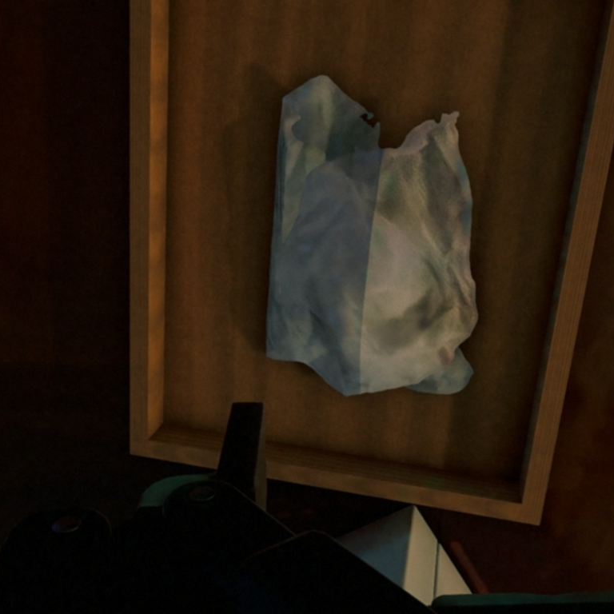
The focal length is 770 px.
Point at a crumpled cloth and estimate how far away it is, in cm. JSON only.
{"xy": [405, 293], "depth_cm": 28.0}
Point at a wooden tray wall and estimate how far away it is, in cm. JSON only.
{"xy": [150, 182], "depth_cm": 29.0}
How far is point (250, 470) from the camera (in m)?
0.127
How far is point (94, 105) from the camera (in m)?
0.311
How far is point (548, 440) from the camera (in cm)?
28.7
